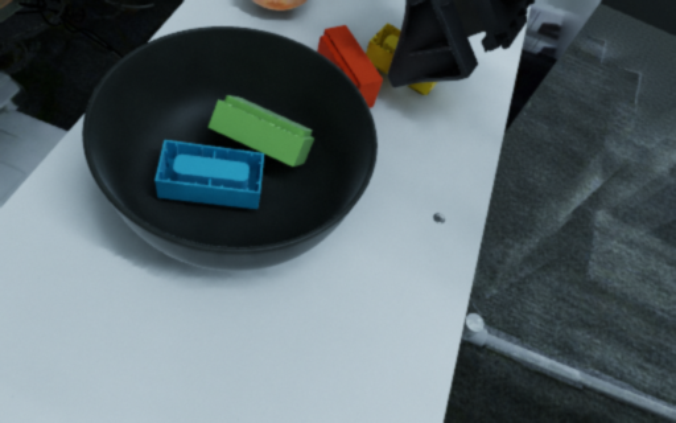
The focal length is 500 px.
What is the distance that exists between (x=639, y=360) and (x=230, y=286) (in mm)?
1158

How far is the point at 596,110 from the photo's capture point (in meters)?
1.56

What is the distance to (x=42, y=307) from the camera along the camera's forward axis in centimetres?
28.5

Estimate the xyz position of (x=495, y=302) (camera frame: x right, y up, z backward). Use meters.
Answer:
(0.360, -0.207, -1.153)

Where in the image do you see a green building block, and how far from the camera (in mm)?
(276, 132), 327 mm

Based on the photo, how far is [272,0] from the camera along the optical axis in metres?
0.42

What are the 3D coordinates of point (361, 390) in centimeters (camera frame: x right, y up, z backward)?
(1.3, -10.4, -29.4)

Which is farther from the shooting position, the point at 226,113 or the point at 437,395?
the point at 226,113

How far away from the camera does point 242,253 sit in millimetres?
253

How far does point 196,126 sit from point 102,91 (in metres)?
0.08

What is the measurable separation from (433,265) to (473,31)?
0.673ft

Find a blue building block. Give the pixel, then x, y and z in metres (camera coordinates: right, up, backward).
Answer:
(226, 171), at (-0.070, 0.025, -0.319)

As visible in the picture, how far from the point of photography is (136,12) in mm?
1413

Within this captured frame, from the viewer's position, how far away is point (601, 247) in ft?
4.23

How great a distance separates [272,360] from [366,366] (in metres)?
0.06

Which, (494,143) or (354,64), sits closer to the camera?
(354,64)

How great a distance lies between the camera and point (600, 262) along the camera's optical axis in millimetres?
1266

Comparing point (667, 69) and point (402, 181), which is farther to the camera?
point (667, 69)

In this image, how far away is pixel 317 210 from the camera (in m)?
0.34
